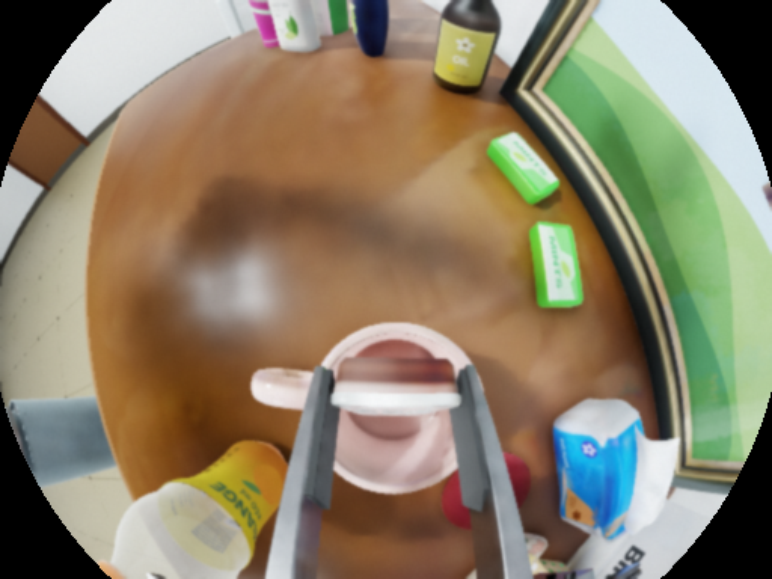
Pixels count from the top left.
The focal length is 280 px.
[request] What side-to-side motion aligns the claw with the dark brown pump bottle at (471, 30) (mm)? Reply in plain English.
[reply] The lateral move that lines the hand up with the dark brown pump bottle at (471, 30) is 90mm right.
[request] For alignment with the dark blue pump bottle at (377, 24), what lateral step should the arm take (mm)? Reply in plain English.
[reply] The lateral move that lines the hand up with the dark blue pump bottle at (377, 24) is 16mm left.
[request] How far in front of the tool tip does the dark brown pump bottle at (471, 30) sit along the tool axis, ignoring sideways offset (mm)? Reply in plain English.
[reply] The dark brown pump bottle at (471, 30) lies ahead of the gripper tips, along the gripper axis, by 256mm.
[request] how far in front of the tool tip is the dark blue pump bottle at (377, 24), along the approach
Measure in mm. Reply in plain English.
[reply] Projected onto the approach axis, the distance from the fingertips to the dark blue pump bottle at (377, 24) comes to 359mm.
